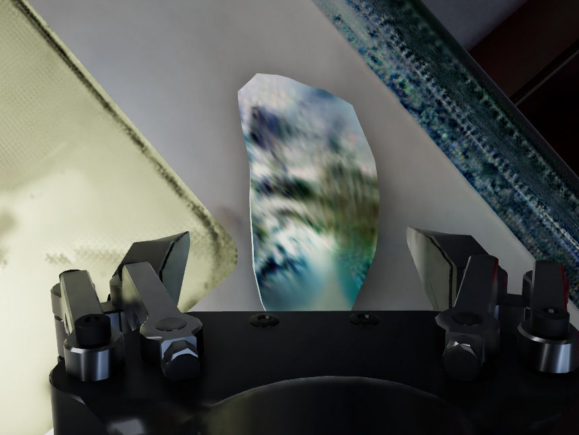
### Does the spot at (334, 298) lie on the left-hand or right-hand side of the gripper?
Right.

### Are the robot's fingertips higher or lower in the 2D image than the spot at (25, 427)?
In the 2D image, the robot's fingertips appear higher than the spot at (25, 427).

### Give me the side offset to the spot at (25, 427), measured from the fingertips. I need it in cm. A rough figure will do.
Just about 11 cm left.

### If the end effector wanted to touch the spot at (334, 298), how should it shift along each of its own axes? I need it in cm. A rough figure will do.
The gripper should go 1 cm right, 3 cm down and 1 cm forward.

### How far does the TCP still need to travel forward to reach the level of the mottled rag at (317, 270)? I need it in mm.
About 16 mm along the axis.

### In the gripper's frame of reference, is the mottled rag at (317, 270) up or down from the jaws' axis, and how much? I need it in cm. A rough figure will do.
Shift 2 cm down.

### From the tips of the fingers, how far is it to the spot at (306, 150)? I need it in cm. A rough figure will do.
About 3 cm straight-line.

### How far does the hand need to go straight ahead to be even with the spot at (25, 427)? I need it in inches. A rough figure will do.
Roughly 1 in.

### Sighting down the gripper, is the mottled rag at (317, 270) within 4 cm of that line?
Yes

